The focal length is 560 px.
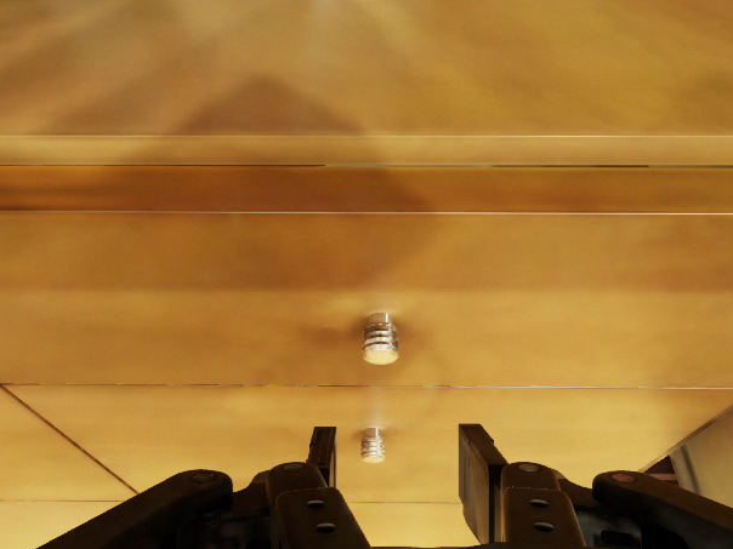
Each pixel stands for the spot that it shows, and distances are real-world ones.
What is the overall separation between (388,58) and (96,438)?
0.890 feet

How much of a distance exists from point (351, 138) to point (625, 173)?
83mm

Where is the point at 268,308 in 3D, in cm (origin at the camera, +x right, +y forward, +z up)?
(-3.6, 20.4, -1.2)

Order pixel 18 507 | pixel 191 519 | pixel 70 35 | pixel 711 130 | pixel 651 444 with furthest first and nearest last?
pixel 18 507 > pixel 651 444 > pixel 70 35 > pixel 711 130 > pixel 191 519

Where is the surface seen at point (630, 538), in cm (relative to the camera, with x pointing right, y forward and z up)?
(5.3, 11.5, -5.3)

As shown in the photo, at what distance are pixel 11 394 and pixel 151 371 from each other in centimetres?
8.2

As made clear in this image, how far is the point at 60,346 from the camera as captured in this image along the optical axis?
0.228m

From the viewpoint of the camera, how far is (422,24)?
19.2 cm

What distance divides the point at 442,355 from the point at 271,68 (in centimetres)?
13.1

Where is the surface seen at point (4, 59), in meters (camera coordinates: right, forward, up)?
(-0.117, 0.179, 0.070)

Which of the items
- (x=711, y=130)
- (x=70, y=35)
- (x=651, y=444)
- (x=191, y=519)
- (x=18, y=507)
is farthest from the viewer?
(x=18, y=507)

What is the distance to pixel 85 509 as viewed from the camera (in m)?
0.469

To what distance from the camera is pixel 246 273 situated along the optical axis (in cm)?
18.5

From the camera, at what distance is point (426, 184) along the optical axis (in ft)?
0.548

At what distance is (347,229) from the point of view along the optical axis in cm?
16.7

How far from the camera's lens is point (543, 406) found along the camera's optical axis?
28.2 centimetres

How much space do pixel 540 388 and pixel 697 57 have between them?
0.150 m

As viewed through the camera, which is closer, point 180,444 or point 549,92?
point 549,92

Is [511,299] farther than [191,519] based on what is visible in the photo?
Yes

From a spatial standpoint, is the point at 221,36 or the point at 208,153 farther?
the point at 221,36

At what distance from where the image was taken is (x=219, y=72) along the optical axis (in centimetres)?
17.6

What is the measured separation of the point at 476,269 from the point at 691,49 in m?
0.101

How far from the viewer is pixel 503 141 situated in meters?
0.161
